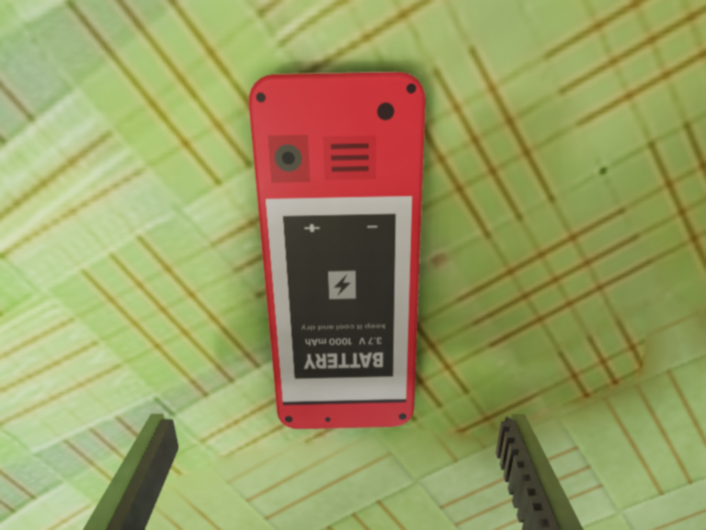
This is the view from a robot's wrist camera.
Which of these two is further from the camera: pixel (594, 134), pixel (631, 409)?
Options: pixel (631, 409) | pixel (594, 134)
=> pixel (631, 409)
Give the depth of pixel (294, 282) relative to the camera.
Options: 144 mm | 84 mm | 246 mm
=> 144 mm
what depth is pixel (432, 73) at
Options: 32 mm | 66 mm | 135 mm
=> 135 mm
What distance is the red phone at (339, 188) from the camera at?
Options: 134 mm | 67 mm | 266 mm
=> 134 mm
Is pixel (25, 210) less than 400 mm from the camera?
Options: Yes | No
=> Yes
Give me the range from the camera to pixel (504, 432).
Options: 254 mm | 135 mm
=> 135 mm
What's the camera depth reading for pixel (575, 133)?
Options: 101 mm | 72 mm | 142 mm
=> 142 mm
